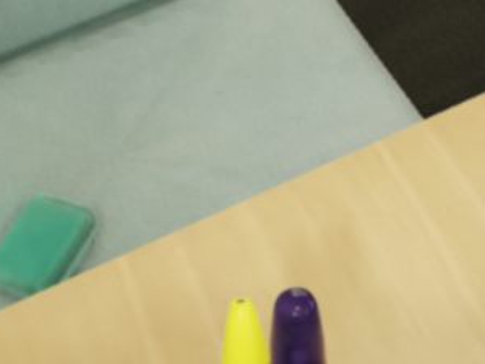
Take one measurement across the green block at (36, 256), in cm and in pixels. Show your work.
Actual span ≈ 9.5 cm
Opposite edges: (12, 294), (73, 203)
Apparent span = √((73 − 12)² + (294 − 203)²) = 110 px
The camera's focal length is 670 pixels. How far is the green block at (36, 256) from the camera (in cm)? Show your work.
Depth = focal length × actual span / apparent span = 670 × 9.5 / 110 = 57.9 cm
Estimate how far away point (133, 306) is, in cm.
27.5
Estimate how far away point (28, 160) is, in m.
0.676
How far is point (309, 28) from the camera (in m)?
0.759
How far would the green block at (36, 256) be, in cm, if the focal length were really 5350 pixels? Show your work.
Depth = focal length × actual span / apparent span = 5350 × 9.5 / 110 = 462.0 cm
